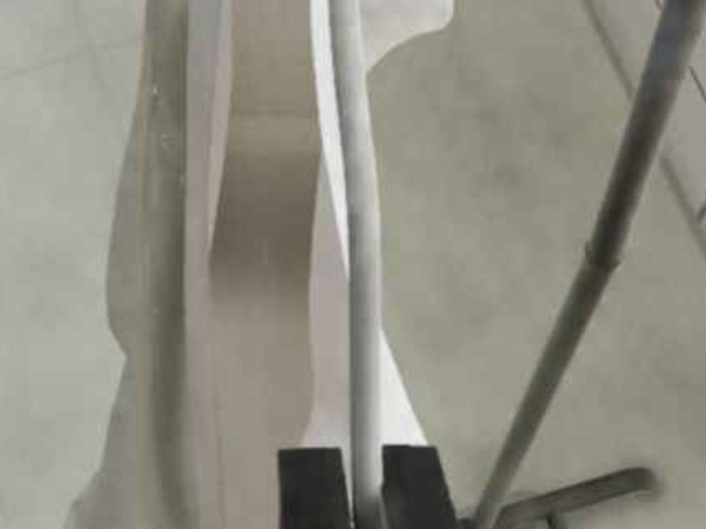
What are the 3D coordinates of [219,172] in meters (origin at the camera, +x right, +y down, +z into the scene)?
(-0.028, -0.019, 0.352)

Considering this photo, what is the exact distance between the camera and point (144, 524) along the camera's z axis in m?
0.499

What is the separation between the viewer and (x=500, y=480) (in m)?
1.482

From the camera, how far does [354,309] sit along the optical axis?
0.163 metres

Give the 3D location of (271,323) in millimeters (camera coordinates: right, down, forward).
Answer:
(-19, 14, 395)

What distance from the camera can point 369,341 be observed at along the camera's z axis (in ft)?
0.536

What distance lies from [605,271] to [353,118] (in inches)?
36.78

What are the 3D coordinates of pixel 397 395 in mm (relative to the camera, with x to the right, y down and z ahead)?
(7, 22, 285)

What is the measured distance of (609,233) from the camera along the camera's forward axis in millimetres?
1043

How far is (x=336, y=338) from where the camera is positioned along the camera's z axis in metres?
0.300

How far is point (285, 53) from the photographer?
42.5 cm

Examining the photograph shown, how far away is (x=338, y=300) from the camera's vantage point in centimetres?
29.6

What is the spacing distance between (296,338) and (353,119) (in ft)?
0.760

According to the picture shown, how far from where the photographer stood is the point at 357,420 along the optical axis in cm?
16.5
